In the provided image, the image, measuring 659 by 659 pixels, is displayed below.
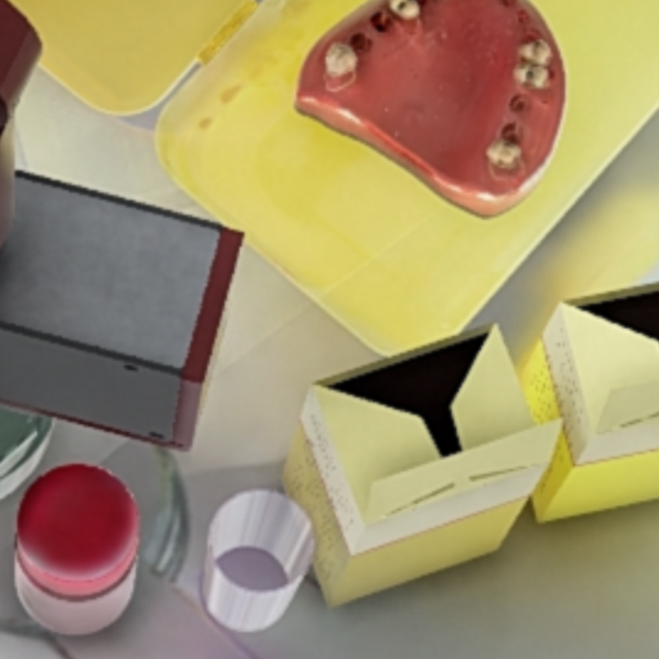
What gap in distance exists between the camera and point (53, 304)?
963 mm

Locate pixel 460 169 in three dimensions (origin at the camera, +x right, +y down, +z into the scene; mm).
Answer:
(41, -50, 1169)

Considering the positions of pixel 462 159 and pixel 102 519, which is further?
pixel 462 159

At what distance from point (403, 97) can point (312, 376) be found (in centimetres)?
9.2

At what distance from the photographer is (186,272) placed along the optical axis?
3.178 ft

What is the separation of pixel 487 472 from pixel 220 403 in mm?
152

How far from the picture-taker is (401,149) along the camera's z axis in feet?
3.848

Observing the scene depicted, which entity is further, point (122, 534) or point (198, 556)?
point (198, 556)

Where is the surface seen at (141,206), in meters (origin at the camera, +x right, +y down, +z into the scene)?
(-0.049, -0.032, 0.973)

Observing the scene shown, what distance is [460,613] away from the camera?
1151 mm

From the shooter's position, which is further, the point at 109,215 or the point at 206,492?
the point at 206,492

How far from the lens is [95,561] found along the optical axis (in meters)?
1.064

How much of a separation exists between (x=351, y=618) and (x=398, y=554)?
0.179 ft

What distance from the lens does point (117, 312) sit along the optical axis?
964 mm

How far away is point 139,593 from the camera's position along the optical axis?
3.753ft

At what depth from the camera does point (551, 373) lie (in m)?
1.094

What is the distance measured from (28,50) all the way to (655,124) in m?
0.413
